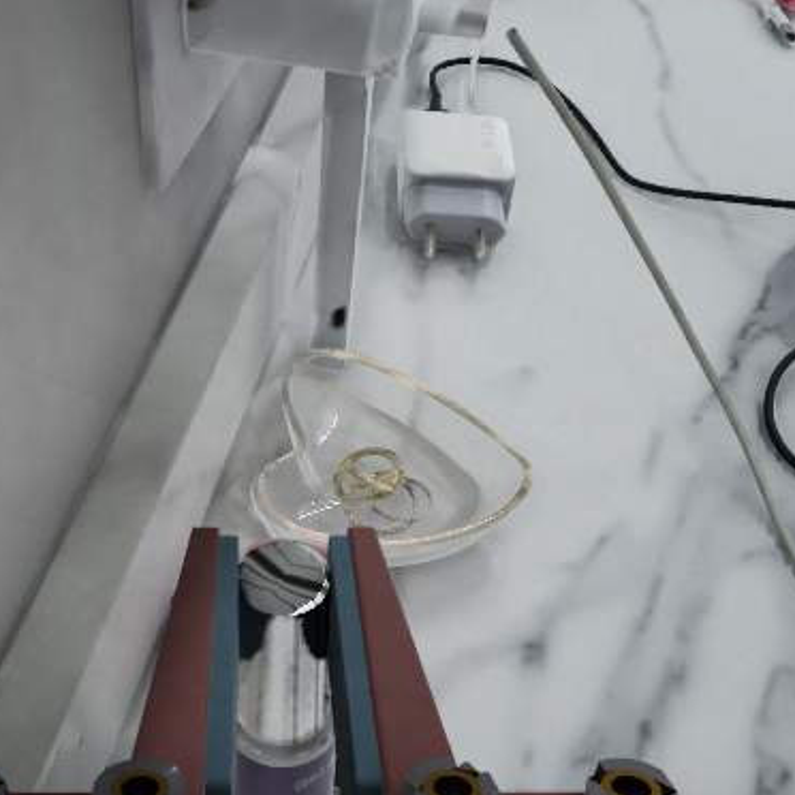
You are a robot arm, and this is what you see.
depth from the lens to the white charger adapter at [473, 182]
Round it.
19 inches
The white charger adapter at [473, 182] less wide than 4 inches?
Yep
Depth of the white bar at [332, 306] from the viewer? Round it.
16 inches
